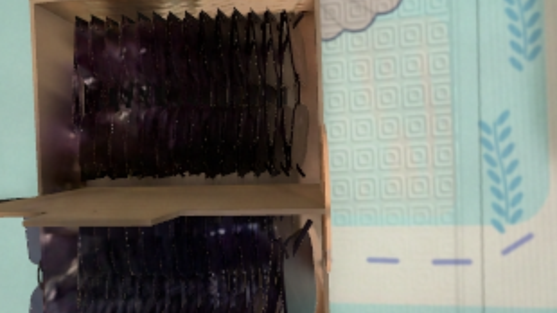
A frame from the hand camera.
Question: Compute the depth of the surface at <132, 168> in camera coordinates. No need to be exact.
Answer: 9 inches.

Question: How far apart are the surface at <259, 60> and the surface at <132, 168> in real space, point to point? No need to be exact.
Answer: approx 5 inches

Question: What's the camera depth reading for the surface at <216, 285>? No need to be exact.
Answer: 9 inches.

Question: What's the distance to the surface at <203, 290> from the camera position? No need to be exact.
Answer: Roughly 9 inches from the viewpoint.

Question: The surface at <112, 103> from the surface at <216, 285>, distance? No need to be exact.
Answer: Just about 7 inches.

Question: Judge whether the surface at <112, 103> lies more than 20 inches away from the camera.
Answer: No.

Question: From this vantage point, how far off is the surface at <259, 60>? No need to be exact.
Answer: Its depth is about 8 inches.

